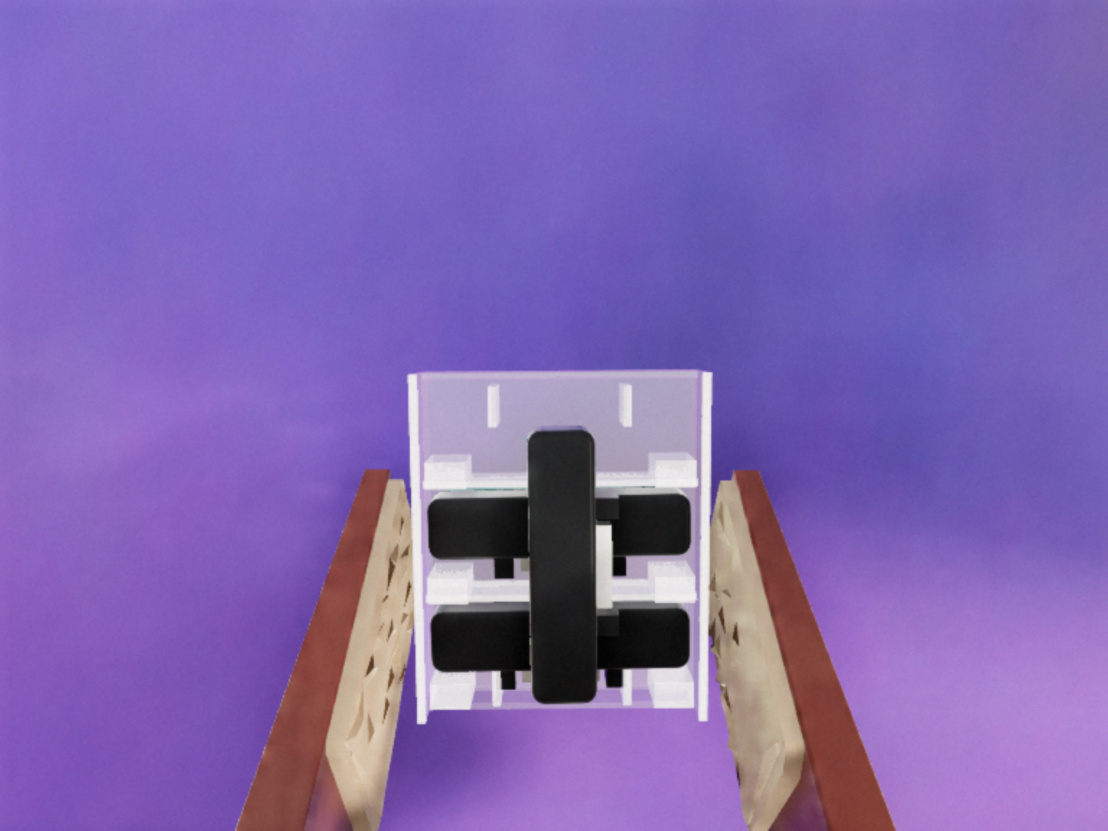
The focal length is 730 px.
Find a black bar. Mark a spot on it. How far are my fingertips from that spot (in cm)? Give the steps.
Where the fingertips would meet: at (561, 528), depth ≈ 11.1 cm
Black bar: at (556, 547), depth ≈ 10.2 cm
Ahead = object depth - fingertip depth = 10.2 - 11.1 = -0.9 cm
Right of the fingertips ≈ -0.1 cm
Down from the fingertips ≈ 0.1 cm
Distance = √(ahead² + right² + down²) = √((-0.9)² + (-0.1)² + 0.1²) = 0.9 cm
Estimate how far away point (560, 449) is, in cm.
10.1
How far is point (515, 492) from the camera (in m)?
0.112
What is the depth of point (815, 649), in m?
0.082
